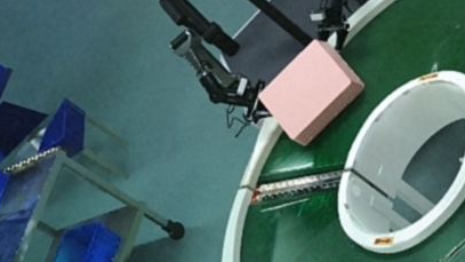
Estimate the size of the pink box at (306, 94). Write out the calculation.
Physical span ≈ 31.4 cm
Edges: (278, 123), (343, 59)
Span in the image = √((343 − 278)² + (123 − 59)²) = 91 px
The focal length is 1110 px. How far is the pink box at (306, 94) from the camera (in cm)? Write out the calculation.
Depth = focal length × physical span / span in the image = 1110 × 31.4 / 91 = 383.0 cm
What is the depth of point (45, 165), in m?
5.15
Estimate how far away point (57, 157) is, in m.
5.12
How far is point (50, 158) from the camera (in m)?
5.15
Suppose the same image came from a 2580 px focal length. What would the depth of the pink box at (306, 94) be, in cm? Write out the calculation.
Depth = focal length × physical span / span in the image = 2580 × 31.4 / 91 = 890.2 cm
